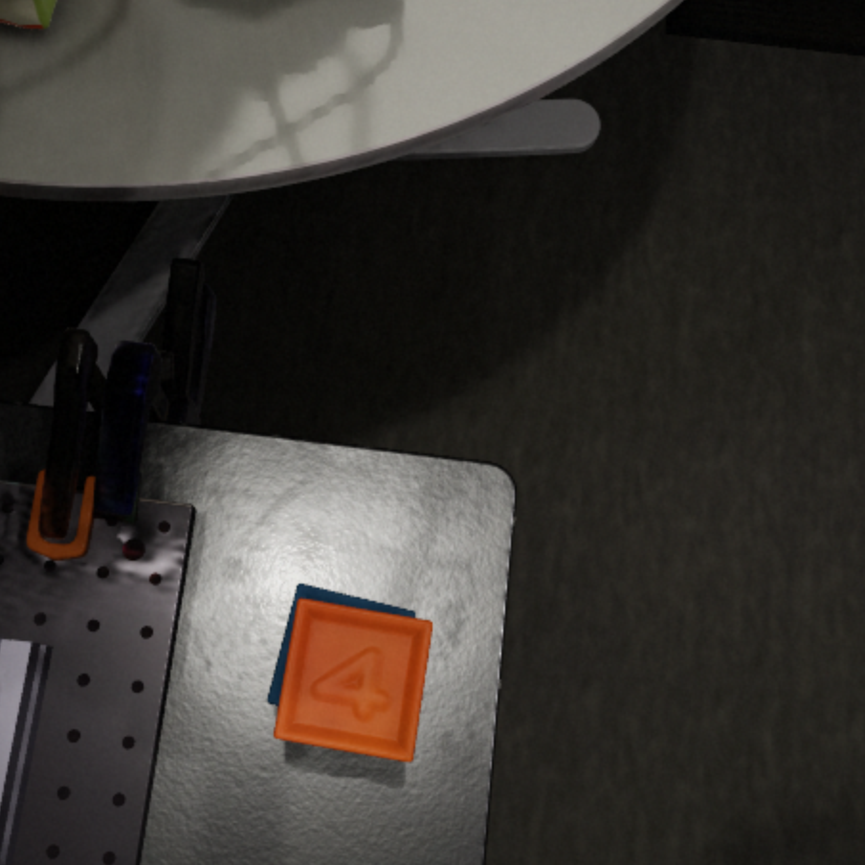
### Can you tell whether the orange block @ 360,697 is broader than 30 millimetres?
Yep

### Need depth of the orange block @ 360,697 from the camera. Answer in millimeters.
392

